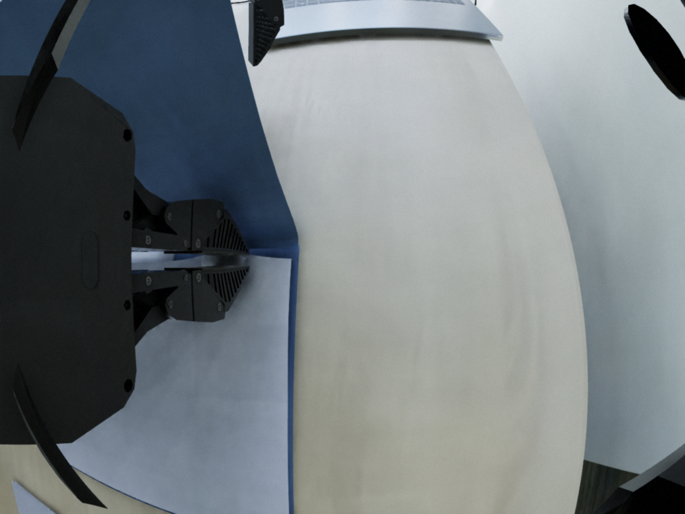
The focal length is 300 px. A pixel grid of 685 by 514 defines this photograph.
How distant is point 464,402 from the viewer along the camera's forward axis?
18.1 centimetres

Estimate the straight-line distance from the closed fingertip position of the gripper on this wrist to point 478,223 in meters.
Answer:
0.192

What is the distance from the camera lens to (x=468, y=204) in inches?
9.22

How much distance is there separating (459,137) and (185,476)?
1.230ft

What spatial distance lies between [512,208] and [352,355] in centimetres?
18.1

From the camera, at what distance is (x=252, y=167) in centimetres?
15.5

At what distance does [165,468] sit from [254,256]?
0.609 feet

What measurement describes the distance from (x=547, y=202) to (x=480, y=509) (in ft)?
0.866

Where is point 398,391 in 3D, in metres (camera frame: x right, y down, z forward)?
(0.038, 0.090, 0.187)

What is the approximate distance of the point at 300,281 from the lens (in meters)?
0.219

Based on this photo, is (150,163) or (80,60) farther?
(150,163)

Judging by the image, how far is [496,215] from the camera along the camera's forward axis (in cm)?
22.9

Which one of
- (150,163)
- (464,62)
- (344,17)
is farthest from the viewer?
(344,17)

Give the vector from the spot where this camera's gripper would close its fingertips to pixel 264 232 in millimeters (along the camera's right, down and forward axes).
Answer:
(20, -21, 16)

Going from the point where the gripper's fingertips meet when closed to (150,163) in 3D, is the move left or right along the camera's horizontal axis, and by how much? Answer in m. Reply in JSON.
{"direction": "left", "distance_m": 0.034}

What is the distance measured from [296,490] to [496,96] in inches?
16.65

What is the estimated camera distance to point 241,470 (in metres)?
0.167

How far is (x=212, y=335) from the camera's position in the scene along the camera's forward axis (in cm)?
19.9

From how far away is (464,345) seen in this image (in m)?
0.195

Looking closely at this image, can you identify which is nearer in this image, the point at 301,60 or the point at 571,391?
the point at 571,391

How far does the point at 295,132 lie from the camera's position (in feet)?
0.890

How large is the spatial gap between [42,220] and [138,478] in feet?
0.816

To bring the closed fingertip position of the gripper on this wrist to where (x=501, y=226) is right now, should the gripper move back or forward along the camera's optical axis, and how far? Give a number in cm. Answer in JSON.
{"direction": "forward", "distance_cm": 2.4}

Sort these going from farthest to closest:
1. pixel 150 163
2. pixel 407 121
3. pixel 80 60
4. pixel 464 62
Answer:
pixel 464 62, pixel 407 121, pixel 150 163, pixel 80 60

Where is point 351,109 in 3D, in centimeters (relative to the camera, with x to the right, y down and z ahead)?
(0.9, -14.8, 27.9)

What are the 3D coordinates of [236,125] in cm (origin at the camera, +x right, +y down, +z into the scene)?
(-5.1, -6.3, 12.9)

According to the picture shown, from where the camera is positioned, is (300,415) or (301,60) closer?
(300,415)
